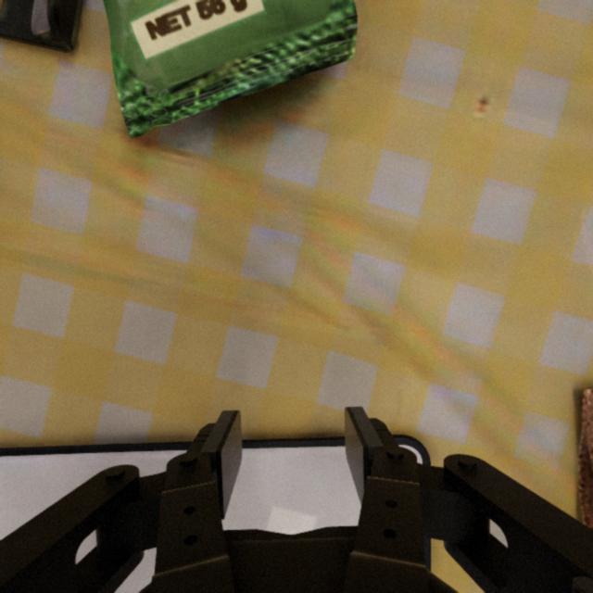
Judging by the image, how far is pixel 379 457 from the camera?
105 mm

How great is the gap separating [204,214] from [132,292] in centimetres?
5.4

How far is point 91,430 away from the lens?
0.632 ft

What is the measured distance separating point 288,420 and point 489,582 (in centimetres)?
11.8

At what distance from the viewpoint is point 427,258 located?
0.183 metres

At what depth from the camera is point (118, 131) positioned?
17.9 centimetres

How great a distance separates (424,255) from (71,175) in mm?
180

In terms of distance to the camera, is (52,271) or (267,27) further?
(52,271)

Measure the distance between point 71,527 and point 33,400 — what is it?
0.470ft

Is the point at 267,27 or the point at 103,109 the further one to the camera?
the point at 103,109

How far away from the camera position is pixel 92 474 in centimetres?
19.0

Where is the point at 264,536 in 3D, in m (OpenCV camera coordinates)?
(-0.007, 0.051, 0.078)

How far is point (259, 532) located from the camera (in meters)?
0.079

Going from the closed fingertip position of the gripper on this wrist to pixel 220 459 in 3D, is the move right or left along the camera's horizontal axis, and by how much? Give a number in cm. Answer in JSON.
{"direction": "left", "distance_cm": 2.2}

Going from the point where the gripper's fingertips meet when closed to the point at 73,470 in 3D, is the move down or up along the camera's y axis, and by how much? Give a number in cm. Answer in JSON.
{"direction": "down", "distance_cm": 3.4}

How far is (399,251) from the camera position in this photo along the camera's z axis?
0.183 metres

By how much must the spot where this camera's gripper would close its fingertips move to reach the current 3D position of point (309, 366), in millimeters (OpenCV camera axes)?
(8, -19, 45)

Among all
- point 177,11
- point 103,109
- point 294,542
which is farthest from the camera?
point 103,109

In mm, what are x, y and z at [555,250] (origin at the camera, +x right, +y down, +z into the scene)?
(132, -23, 185)

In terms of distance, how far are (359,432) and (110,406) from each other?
13.8 cm

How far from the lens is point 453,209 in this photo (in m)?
0.182

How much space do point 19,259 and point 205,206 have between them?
98 millimetres

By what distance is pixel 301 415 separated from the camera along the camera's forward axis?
193 mm

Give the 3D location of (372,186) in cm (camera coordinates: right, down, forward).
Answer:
(3.8, -5.5, 18.2)

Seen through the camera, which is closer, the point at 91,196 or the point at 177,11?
the point at 177,11

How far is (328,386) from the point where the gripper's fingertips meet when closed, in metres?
0.050

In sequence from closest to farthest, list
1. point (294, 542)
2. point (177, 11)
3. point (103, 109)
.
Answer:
point (294, 542) < point (177, 11) < point (103, 109)
